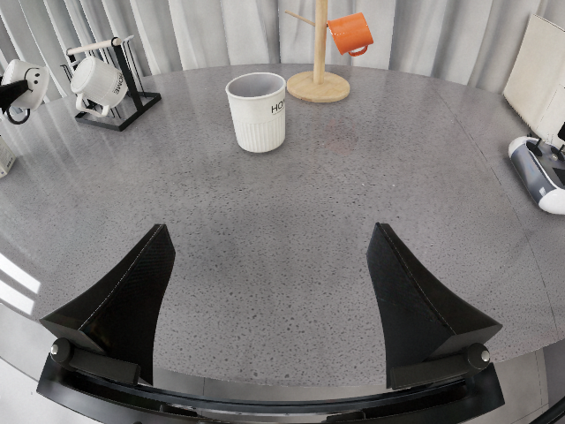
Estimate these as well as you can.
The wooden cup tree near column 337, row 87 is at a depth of 49.3 centimeters.
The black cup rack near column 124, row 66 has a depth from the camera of 39.9 centimeters.
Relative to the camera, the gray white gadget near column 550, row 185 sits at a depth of 27.7 centimeters.
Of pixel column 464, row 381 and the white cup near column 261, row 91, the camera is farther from the white cup near column 261, row 91.
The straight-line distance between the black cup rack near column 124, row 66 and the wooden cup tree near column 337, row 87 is 42.5 centimeters.
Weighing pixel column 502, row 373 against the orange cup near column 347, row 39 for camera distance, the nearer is the orange cup near column 347, row 39.
